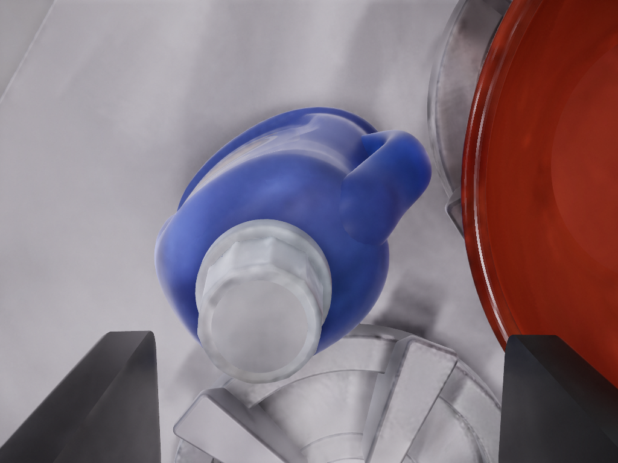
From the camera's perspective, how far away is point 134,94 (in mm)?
216

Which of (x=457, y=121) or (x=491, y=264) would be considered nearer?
(x=491, y=264)

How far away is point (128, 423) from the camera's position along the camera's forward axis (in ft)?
0.232

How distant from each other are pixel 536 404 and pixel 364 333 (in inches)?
6.06

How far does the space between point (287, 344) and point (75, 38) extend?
15.6 centimetres

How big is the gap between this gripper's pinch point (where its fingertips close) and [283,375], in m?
0.017

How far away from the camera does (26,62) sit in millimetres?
214

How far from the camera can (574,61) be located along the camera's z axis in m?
0.188

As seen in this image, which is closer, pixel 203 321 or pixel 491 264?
pixel 203 321

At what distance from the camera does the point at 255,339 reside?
10.1cm

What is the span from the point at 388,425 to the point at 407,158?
0.106 metres

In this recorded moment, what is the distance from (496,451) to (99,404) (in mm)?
201

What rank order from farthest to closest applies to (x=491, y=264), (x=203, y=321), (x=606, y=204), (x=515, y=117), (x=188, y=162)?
(x=188, y=162), (x=606, y=204), (x=515, y=117), (x=491, y=264), (x=203, y=321)

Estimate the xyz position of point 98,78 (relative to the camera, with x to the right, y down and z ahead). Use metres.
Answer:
(-0.070, -0.051, 0.215)

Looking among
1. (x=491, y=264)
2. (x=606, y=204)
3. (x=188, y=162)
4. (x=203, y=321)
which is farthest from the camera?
(x=188, y=162)

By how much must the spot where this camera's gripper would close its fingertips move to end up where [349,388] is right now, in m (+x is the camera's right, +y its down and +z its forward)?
(0.011, 0.033, 0.145)

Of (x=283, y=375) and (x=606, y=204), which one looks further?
(x=606, y=204)

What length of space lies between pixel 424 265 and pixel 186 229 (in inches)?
4.77

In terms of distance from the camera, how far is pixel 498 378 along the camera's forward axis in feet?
0.783

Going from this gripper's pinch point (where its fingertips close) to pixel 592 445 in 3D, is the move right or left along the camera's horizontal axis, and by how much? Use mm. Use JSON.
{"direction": "right", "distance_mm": 22}

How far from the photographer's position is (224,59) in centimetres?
21.5

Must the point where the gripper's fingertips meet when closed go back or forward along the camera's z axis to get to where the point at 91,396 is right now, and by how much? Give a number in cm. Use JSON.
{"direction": "back", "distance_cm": 2.6}

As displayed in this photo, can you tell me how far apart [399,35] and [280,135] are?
0.226 feet

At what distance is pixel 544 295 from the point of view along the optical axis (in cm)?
18.6

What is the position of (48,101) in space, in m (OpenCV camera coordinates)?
(-0.087, -0.043, 0.216)

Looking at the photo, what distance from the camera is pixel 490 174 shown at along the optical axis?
0.164 m

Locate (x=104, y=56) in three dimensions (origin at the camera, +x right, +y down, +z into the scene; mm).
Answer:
(-67, -58, 214)
